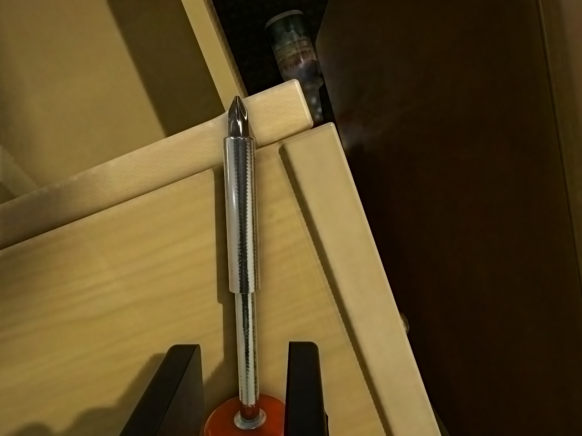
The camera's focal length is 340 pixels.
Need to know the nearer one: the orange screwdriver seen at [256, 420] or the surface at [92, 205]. orange screwdriver seen at [256, 420]
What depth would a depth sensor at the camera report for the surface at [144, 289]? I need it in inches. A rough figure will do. 5
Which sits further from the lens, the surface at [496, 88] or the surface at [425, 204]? surface at [425, 204]
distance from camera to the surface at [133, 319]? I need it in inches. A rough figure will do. 5
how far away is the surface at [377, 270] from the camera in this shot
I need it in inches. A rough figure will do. 5
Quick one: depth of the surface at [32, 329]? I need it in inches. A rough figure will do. 5
